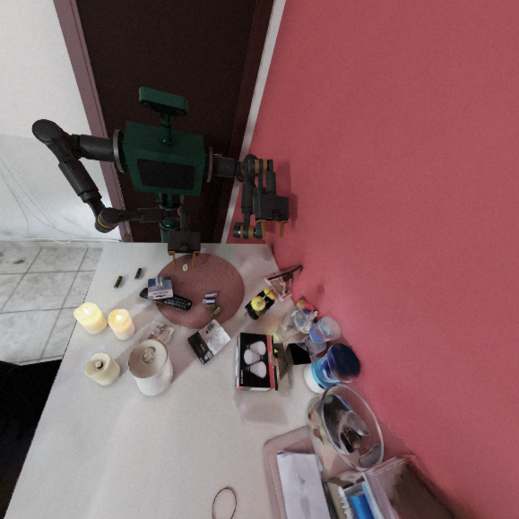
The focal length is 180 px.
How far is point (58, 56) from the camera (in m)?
0.897
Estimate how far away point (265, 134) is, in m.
1.146
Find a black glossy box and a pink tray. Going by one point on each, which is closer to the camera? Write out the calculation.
Black glossy box: at (299, 349), depth: about 63.7 cm
Pink tray: at (270, 452), depth: about 49.1 cm
Depths: 49.1 < 63.7
Closer: pink tray
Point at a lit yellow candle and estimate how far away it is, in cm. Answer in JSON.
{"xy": [125, 321], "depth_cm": 52.7}
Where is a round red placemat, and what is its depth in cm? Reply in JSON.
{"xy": [219, 272], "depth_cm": 86.2}
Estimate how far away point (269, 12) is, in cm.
93.7
